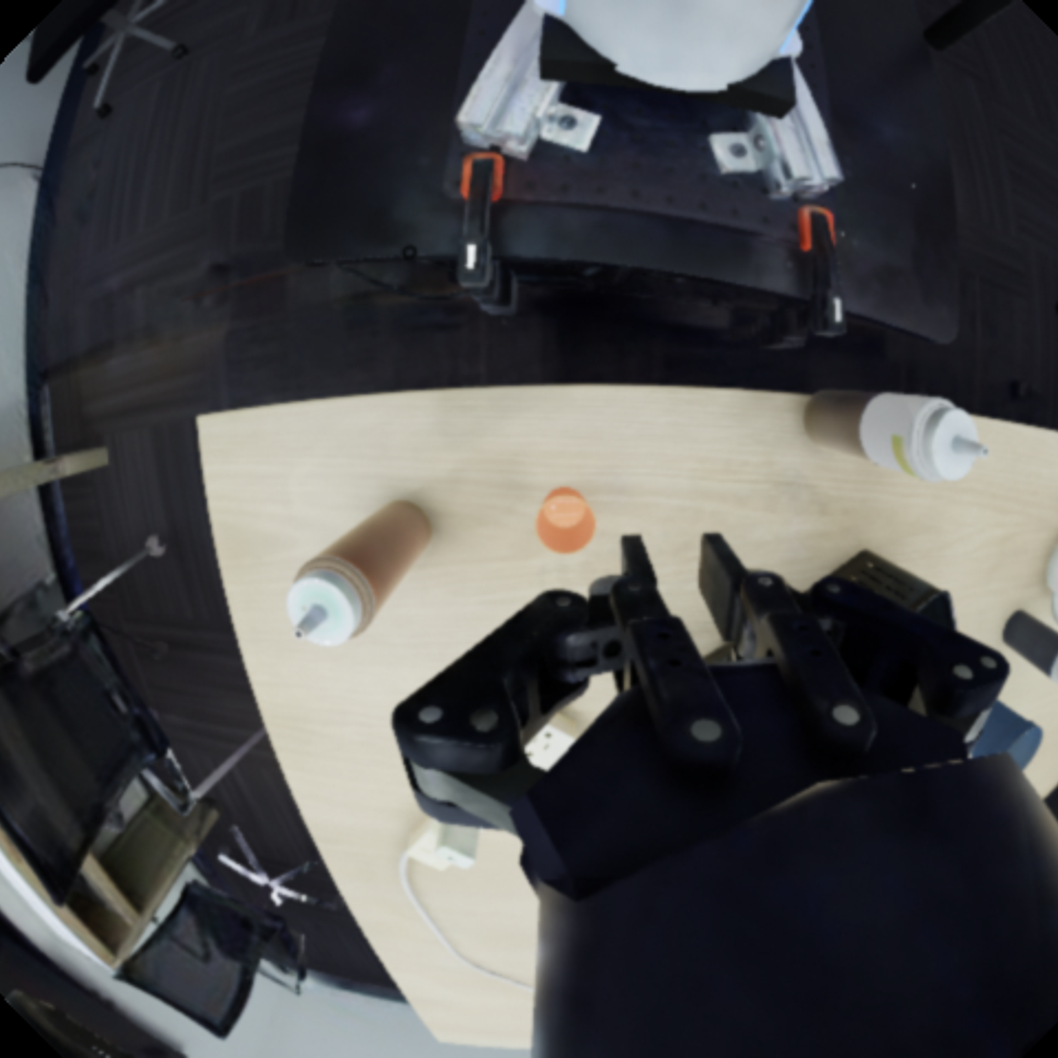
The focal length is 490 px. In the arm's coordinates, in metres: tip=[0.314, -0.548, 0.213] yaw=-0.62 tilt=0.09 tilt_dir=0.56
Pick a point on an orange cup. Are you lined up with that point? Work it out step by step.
Orange cup: at (558, 534)
Spot straight below the gripper: (610, 466)
Gap right in the image: about -0.040 m
Gap up in the image: about -0.046 m
Image right, in the arm's axes = (cos(yaw), sin(yaw)) = (cos(-0.62), sin(-0.62)) = (0.814, -0.581)
Image up, in the arm's axes = (-sin(yaw), cos(yaw)) = (0.581, 0.814)
Move = gap right * image right + gap up * image up = -0.040 * (0.814, -0.581) + (-0.046) * (0.581, 0.814) = (-0.059, -0.014) m
Target = tip + move = (0.314, -0.548) + (-0.059, -0.014) = (0.255, -0.562) m
Distance to move = sqrt((-0.059)^2 + (-0.014)^2) = 0.061 m
Lined up (within 0.02 m)? 0.061 >= 0.02, so no
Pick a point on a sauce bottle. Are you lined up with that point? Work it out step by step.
Sauce bottle: at (386, 547)
Spot straight below the gripper: (610, 466)
Gap right in the image: about -0.143 m
Gap up in the image: about -0.027 m
Image right, in the arm's axes = (cos(yaw), sin(yaw)) = (cos(-0.62), sin(-0.62)) = (0.814, -0.581)
Image up, in the arm's axes = (-sin(yaw), cos(yaw)) = (0.581, 0.814)
Move = gap right * image right + gap up * image up = -0.143 * (0.814, -0.581) + (-0.027) * (0.581, 0.814) = (-0.132, 0.061) m
Target = tip + move = (0.314, -0.548) + (-0.132, 0.061) = (0.182, -0.487) m
Distance to move = sqrt((-0.132)^2 + 0.061^2) = 0.145 m
Lined up (within 0.02 m)? 0.145 >= 0.02, so no
